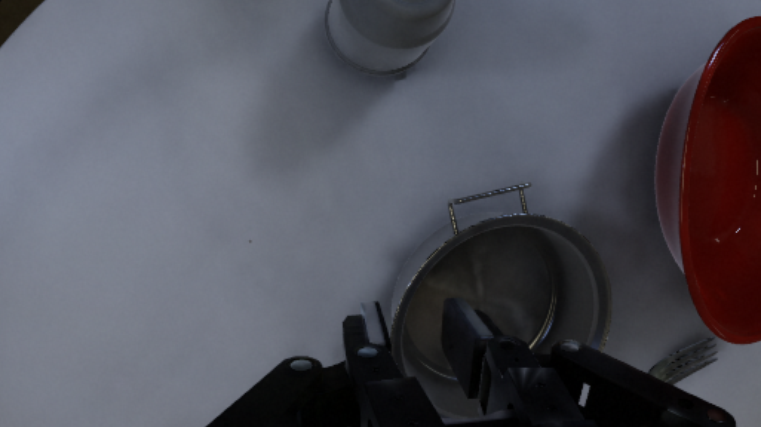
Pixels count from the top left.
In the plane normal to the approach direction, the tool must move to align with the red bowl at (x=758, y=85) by twenty-one centimetres to the right and twelve centimetres up.
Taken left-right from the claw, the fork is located seventeen centimetres to the right.
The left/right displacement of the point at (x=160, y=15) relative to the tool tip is ten centimetres to the left.
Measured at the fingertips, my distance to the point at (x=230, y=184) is ten centimetres.
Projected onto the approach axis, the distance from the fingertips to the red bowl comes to three centimetres.
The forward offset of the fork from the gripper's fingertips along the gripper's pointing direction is four centimetres.
